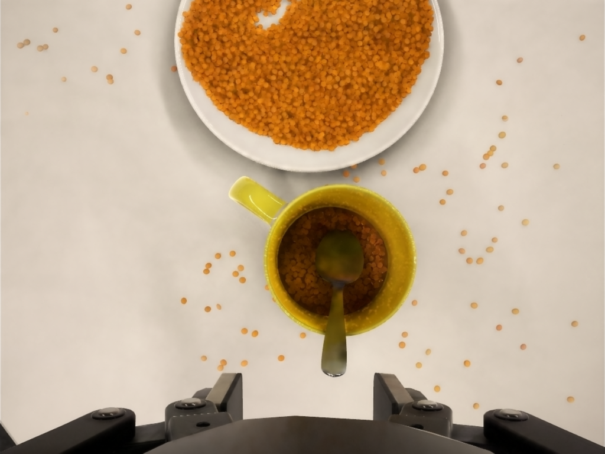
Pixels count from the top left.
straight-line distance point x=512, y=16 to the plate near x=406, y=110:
11 cm
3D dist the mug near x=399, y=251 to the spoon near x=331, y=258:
5 cm
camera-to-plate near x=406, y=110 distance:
38 cm
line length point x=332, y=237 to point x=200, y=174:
11 cm
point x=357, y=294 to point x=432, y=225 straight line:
8 cm
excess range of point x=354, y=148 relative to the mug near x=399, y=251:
5 cm
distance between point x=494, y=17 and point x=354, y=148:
15 cm
